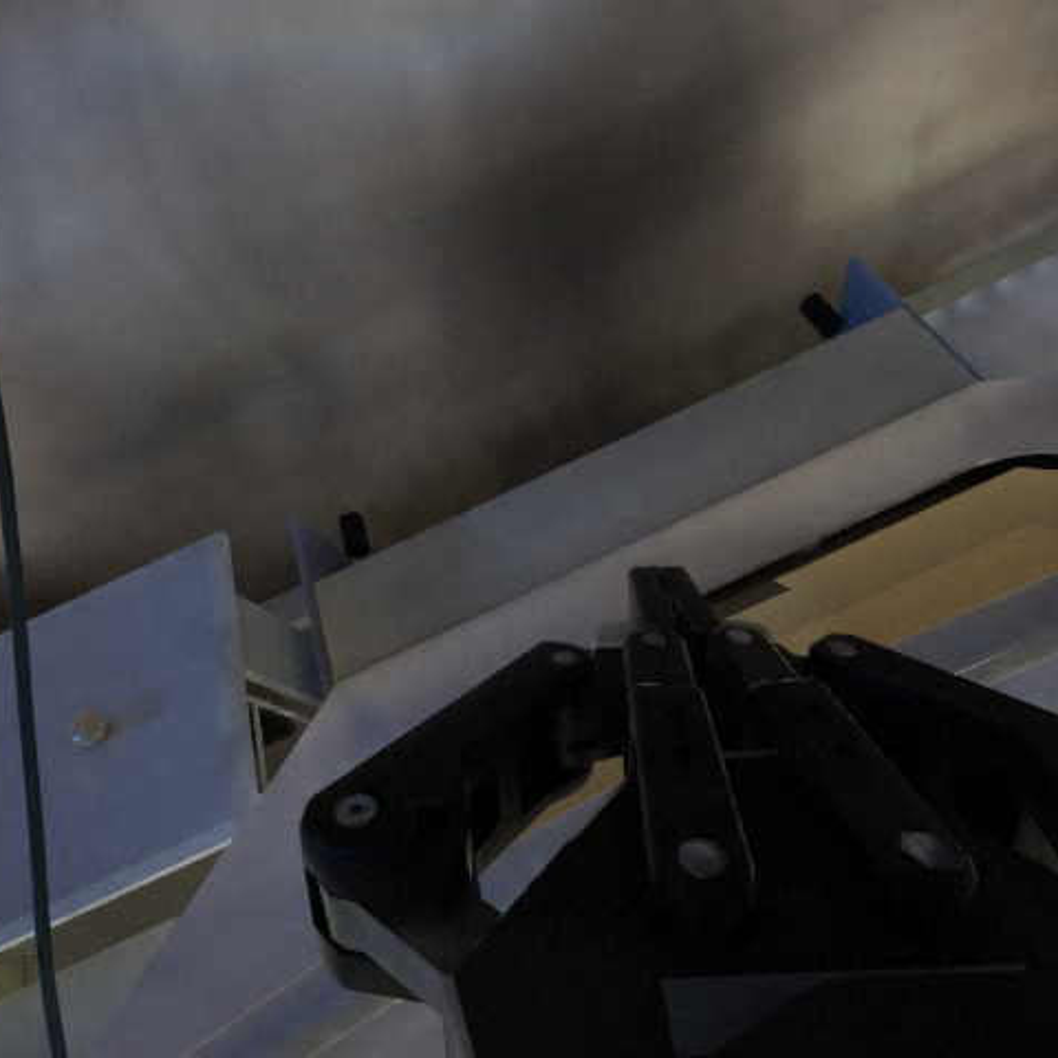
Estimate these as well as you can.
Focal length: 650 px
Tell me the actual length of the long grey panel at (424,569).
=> 0.72 m.
